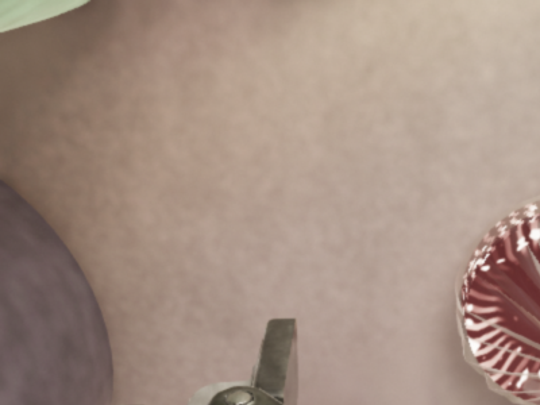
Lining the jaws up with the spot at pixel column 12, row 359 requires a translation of 0.238 metres left and 0.111 metres down.
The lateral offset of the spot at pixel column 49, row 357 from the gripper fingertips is 0.234 metres left.
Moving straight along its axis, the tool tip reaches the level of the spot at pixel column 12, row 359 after 0.195 metres.
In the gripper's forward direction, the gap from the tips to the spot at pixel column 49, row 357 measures 0.231 metres.
